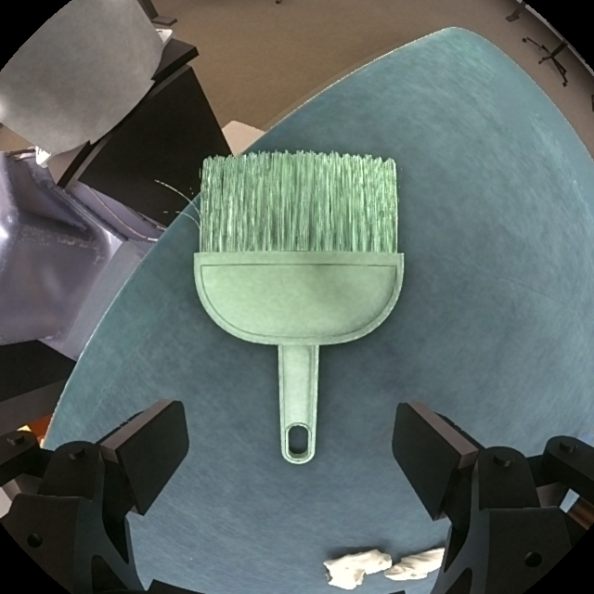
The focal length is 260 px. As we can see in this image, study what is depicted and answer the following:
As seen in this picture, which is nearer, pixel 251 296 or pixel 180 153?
pixel 251 296

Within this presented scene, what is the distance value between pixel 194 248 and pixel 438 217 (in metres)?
0.15

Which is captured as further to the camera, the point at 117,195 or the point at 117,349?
the point at 117,195

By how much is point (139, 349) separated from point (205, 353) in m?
0.05

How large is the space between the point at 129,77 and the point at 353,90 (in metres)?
0.18

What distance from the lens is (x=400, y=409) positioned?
0.244 feet

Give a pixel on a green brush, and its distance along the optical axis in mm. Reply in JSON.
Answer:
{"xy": [346, 287], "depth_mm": 136}

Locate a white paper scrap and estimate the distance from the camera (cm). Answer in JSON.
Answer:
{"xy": [353, 575], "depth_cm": 12.7}

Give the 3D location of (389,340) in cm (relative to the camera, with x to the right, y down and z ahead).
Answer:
(5.5, 2.5, 14.4)

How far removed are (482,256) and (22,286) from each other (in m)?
0.45

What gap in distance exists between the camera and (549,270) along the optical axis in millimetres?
142

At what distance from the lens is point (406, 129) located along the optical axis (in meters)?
0.14

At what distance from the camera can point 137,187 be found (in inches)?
8.81

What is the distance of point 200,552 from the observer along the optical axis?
0.15 meters

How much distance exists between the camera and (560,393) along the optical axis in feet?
0.47

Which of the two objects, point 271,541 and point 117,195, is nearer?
point 271,541

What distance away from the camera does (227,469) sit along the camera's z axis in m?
0.14

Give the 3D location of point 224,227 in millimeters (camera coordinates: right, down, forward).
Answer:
(-41, -39, 138)

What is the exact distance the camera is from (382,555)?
5.11 inches
